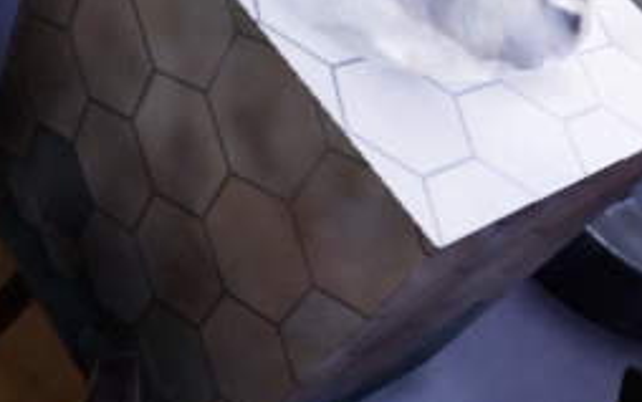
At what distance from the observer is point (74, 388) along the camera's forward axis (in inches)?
37.49

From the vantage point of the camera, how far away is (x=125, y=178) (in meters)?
0.20

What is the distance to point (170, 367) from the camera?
8.16 inches

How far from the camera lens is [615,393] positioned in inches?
13.21

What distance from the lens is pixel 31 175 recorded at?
0.747ft

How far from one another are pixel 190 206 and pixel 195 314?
0.084ft

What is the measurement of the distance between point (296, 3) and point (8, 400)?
83.6 centimetres

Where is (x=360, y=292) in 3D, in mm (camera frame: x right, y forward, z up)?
(7, 156, -16)

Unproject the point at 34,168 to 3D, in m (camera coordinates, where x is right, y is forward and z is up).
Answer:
(-0.073, 0.226, 0.008)

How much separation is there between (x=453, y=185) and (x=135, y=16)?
72mm

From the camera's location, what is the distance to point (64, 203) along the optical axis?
0.22 metres

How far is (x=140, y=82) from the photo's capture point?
18.3 cm

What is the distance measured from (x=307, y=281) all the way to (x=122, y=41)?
63 millimetres

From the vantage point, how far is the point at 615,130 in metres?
0.19

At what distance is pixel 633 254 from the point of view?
0.34 meters

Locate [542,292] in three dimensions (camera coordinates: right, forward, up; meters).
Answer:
(0.082, 0.350, -0.034)

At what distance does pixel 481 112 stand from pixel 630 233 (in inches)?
7.61
